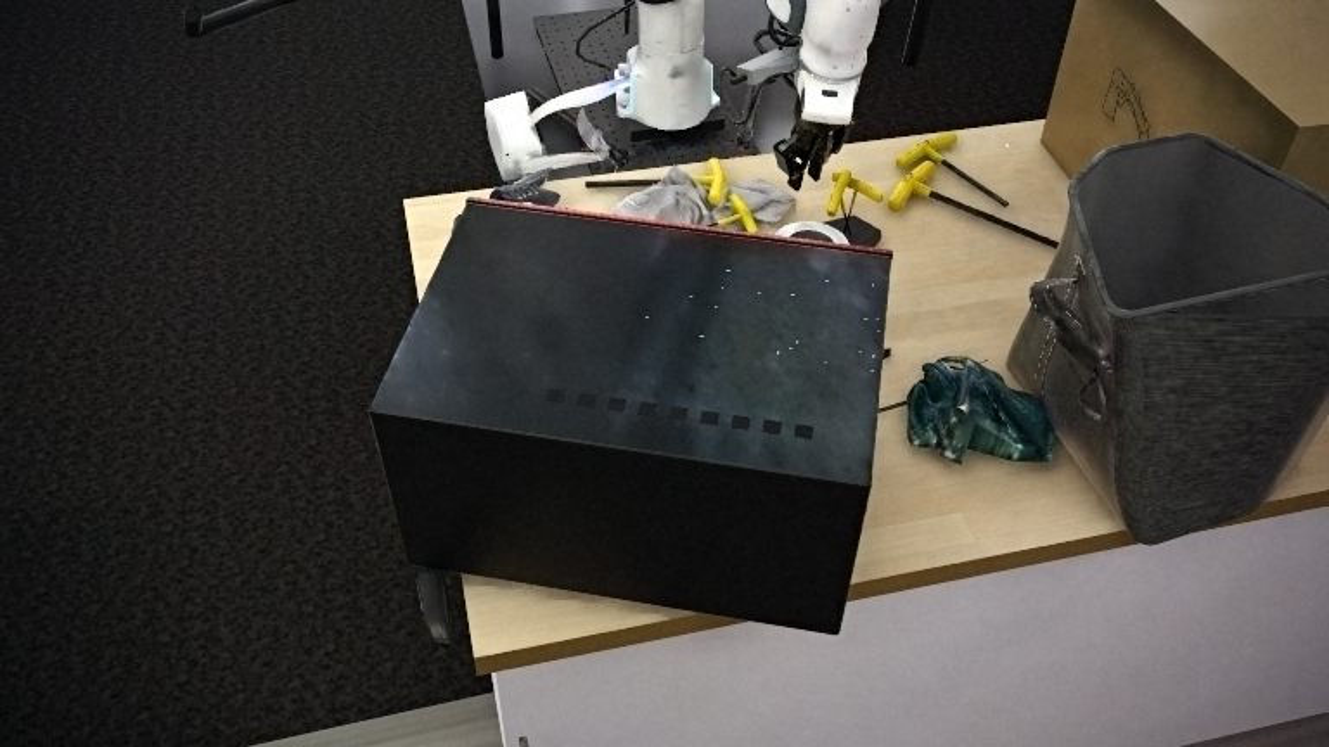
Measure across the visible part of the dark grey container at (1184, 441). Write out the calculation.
Physical span ~ 45.5 cm
Opposite edges: (1116, 516), (1252, 157)
Span in pixels = sqrt((1252 - 1116)**2 + (516 - 157)**2) = 384 px
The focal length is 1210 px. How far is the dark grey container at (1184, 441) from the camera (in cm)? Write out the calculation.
Distance from the camera = focal length * physical span / span in pixels = 1210 * 45.5 / 384 = 143.4 cm
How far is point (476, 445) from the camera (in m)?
1.16
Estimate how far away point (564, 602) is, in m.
1.33
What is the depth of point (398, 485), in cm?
123.1
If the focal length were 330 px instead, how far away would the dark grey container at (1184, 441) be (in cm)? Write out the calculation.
Distance from the camera = focal length * physical span / span in pixels = 330 * 45.5 / 384 = 39.1 cm
